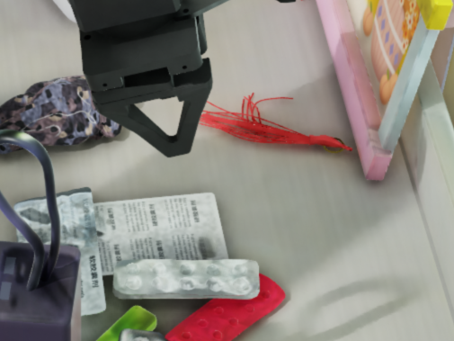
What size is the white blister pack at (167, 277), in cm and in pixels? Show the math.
True span ≈ 8.7 cm
Opposite edges: (113, 277), (258, 277)
Apparent span = 258 - 113 = 145 px
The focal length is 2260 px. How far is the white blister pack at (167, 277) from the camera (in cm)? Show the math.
Distance = focal length × true span / apparent span = 2260 × 8.7 / 145 = 135.6 cm
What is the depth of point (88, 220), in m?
1.382
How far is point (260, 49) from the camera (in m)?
1.519
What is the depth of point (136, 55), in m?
1.239
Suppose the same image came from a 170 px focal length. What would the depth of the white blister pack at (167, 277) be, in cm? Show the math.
Distance = focal length × true span / apparent span = 170 × 8.7 / 145 = 10.2 cm
